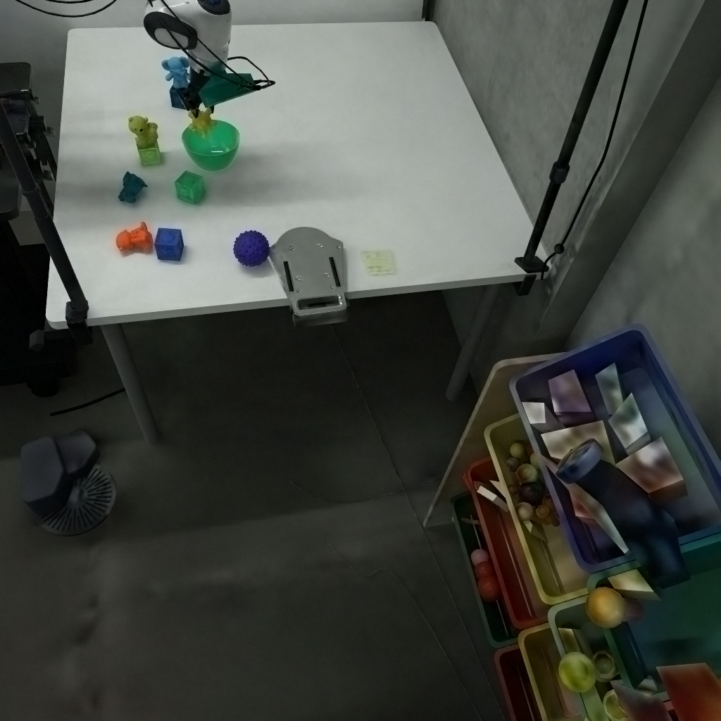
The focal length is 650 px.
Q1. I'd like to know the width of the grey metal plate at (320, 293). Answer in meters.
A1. roughly 0.16 meters

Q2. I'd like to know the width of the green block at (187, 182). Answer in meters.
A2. roughly 0.09 meters

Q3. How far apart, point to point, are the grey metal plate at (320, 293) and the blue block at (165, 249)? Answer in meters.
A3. roughly 0.38 meters

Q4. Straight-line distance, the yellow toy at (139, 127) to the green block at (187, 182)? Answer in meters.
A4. roughly 0.19 meters

